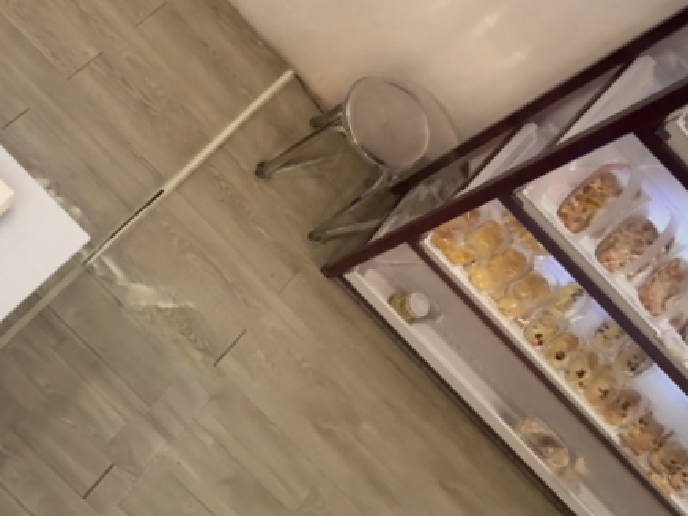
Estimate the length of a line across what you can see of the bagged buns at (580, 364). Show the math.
Real span ≈ 37.8 cm
Edges: (530, 317), (634, 415)
Apparent span = sqrt((634 - 530)^2 + (415 - 317)^2) = 143 px
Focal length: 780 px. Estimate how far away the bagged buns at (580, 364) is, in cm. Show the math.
Depth = focal length * real span / apparent span = 780 * 37.8 / 143 = 206.2 cm
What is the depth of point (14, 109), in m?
2.325
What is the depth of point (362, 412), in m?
2.428
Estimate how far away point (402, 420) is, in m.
2.467
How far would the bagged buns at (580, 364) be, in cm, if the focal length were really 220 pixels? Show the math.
Depth = focal length * real span / apparent span = 220 * 37.8 / 143 = 58.2 cm
